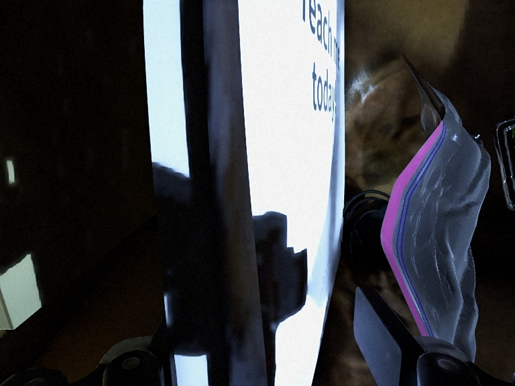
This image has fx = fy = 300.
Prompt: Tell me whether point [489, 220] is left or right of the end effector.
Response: right

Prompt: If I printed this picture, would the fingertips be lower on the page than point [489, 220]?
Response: yes

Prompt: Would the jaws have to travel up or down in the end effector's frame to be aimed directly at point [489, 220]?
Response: down

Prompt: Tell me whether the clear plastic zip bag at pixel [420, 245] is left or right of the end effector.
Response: right

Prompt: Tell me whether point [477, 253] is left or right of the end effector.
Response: right

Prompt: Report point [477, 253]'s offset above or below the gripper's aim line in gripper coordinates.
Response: down 2.4 inches

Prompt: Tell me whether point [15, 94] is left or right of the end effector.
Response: left

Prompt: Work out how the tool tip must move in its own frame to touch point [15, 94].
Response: left 4.0 inches; up 3.3 inches; forward 0.4 inches

